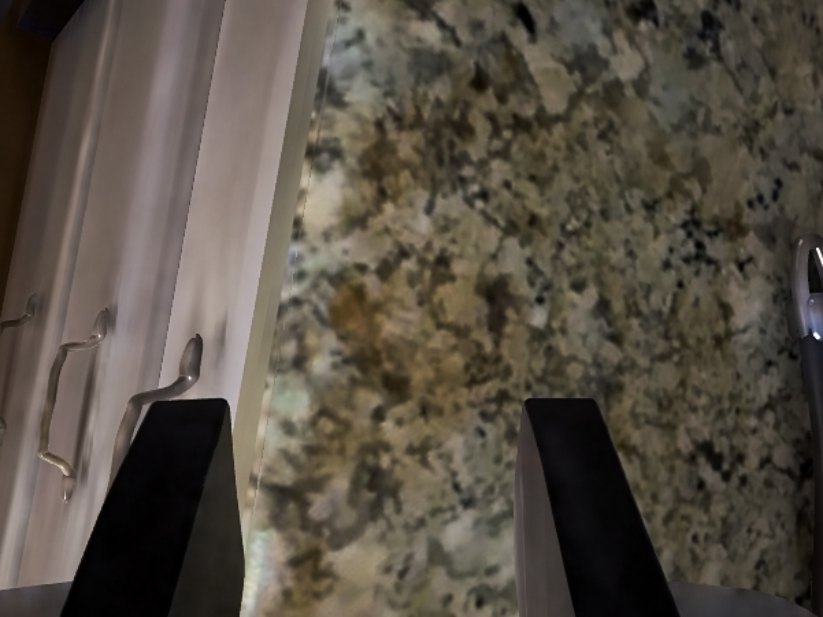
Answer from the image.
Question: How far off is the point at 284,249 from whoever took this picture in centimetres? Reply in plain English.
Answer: Approximately 30.0 centimetres.

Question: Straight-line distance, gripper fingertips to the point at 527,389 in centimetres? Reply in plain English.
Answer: The gap is 23.6 centimetres.

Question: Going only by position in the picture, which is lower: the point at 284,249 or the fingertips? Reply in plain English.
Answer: The fingertips are lower in the picture.

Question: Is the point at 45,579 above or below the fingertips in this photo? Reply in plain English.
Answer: The point at 45,579 appears below the fingertips in the photo.

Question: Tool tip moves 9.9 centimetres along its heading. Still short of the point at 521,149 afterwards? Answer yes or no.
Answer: Yes.

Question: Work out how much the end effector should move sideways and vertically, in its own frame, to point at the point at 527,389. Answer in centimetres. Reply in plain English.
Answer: The sideways and vertical offset from the gripper's axis to the point at 527,389 is 4.8 centimetres to the right and 9.6 centimetres down.

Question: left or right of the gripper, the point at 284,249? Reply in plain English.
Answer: Left, no doubt.

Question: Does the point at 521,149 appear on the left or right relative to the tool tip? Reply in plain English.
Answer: Right for the point at 521,149.

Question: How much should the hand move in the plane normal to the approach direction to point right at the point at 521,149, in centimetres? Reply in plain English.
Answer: You'd move 4.5 centimetres to the right and 2.0 centimetres down.

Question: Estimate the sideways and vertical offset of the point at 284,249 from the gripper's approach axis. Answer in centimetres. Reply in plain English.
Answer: To line the gripper up with the point at 284,249 in its own frame, it should move 3.1 centimetres to the left and 4.2 centimetres down.

